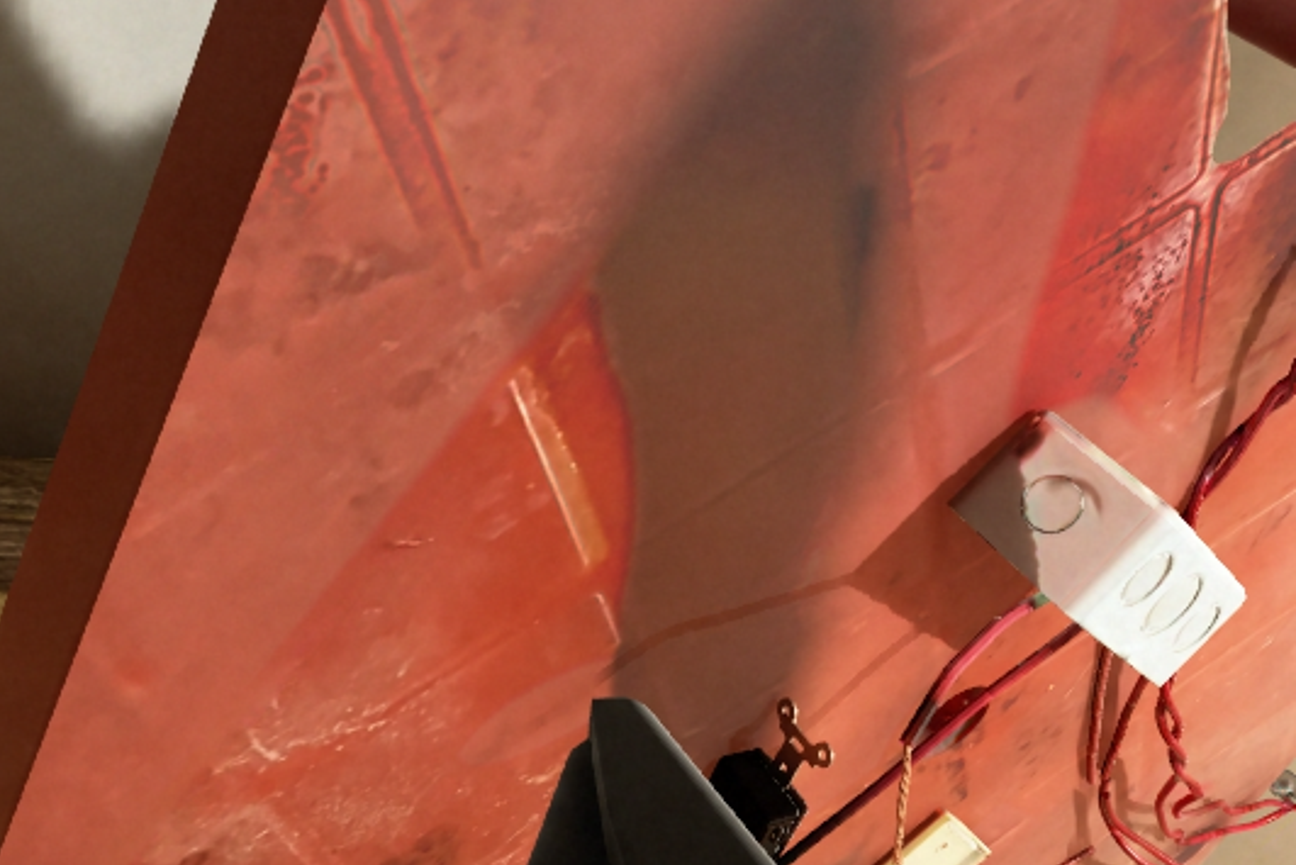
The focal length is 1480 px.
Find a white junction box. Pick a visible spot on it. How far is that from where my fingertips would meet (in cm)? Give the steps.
Where the fingertips would meet: at (607, 799), depth: about 9.1 cm
White junction box: at (1109, 517), depth: about 47.2 cm
Forward = object depth - fingertip depth = 47.2 - 9.1 = 38.1 cm
Right of the fingertips: about 18.4 cm
Down from the fingertips: about 1.4 cm
Straight-line distance = sqrt(forward^2 + right^2 + down^2) = sqrt(38.1^2 + 18.4^2 + 1.4^2) = 42.3 cm
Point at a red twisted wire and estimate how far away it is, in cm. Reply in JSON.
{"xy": [1285, 790], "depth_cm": 94.2}
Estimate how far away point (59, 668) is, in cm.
35.7
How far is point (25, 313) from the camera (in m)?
1.15
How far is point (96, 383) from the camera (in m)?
0.35
